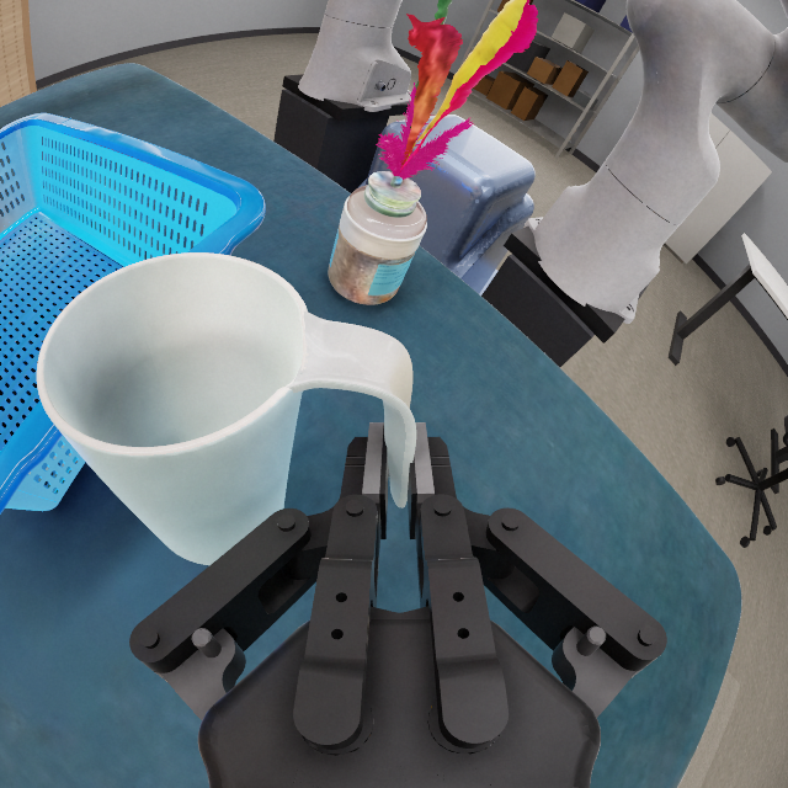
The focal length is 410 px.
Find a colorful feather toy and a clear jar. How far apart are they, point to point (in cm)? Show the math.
Colorful feather toy: pixel (496, 40), depth ≈ 14.4 cm
Clear jar: pixel (347, 267), depth ≈ 31.3 cm
Gap across the image ≈ 11.6 cm
Depth gap = 31.3 - 14.4 = 16.9 cm
Straight-line distance = √(gap across the image² + depth gap²) = √(11.6² + 16.9²) = 20.5 cm
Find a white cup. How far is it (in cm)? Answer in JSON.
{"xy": [206, 342], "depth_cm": 14.6}
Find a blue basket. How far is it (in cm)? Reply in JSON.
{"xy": [221, 233], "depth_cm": 20.1}
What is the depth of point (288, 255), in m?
0.352
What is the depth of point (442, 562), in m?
0.088
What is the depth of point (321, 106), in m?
0.531
